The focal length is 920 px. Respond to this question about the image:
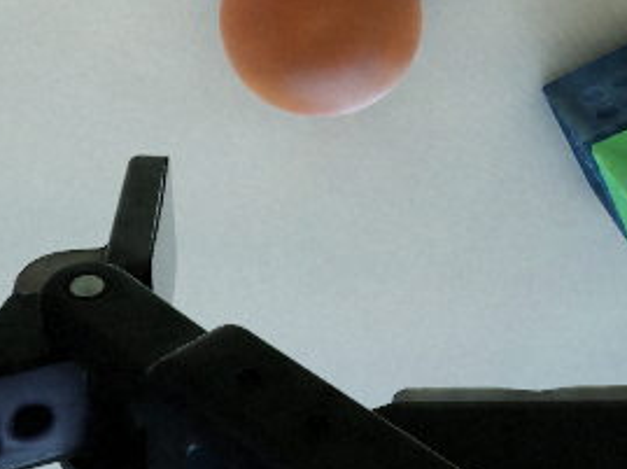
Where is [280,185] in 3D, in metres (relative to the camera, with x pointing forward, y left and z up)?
(0.396, 0.014, 0.021)

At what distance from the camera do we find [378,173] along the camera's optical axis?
15.60 inches

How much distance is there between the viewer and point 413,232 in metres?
0.412

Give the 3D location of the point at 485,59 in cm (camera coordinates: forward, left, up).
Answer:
(37.2, -6.9, 7.0)

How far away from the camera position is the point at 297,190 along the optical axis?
0.398m

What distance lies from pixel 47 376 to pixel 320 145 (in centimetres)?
28.5

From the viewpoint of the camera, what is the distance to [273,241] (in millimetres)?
411

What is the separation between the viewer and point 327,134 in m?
0.385

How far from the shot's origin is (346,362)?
17.57 inches

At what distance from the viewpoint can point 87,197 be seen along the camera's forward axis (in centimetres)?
39.4

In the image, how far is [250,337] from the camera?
3.81 inches

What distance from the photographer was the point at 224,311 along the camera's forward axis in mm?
428

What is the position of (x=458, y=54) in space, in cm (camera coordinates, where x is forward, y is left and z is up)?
(37.0, -5.8, 7.2)

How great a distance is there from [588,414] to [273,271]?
322 mm
